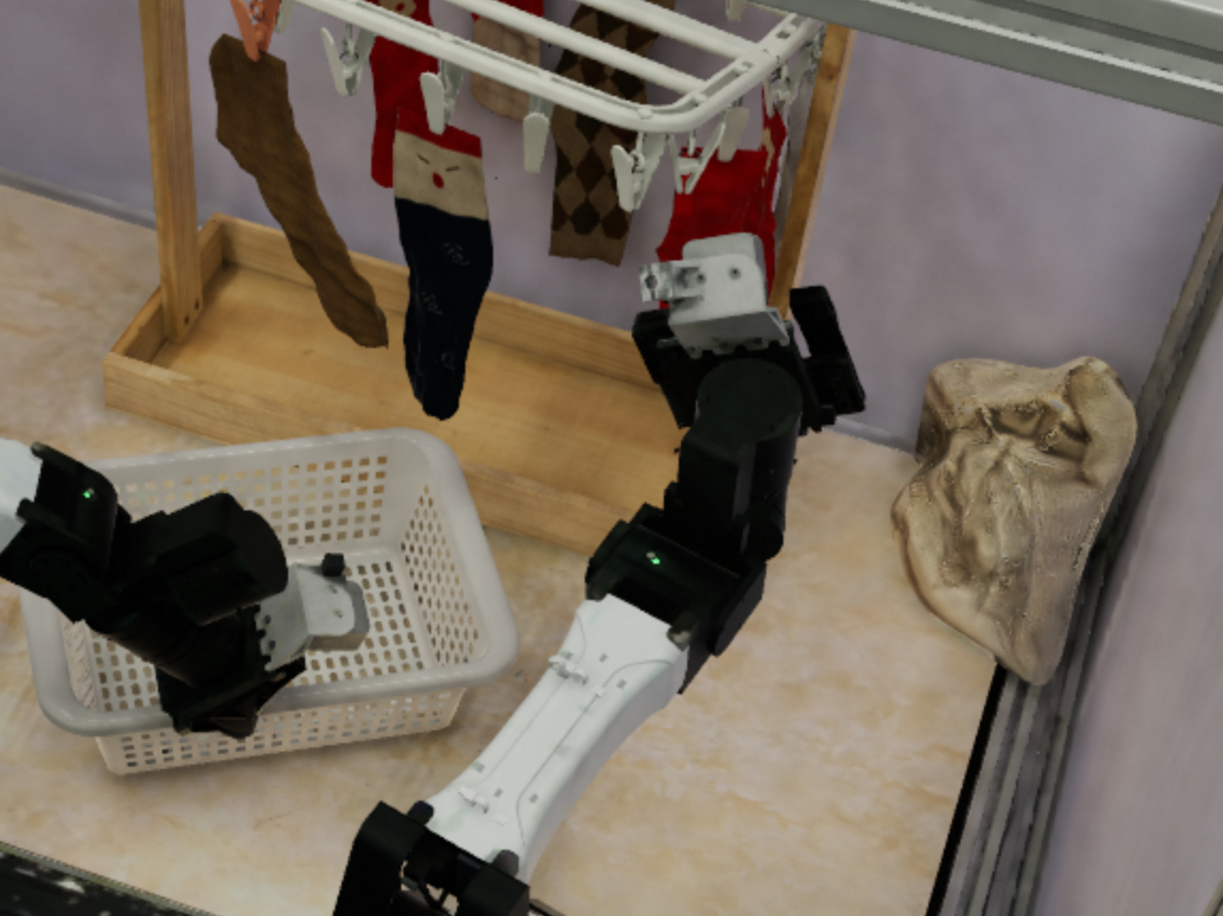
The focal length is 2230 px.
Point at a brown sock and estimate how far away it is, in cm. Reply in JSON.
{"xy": [248, 122], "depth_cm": 156.8}
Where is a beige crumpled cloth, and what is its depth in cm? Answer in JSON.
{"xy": [1038, 436], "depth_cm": 181.1}
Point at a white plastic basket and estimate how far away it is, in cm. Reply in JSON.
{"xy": [496, 624], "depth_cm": 164.4}
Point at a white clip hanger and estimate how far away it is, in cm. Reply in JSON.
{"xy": [799, 30], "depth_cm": 155.5}
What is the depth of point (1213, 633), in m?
1.227
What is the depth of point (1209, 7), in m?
0.541
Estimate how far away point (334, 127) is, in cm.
197.8
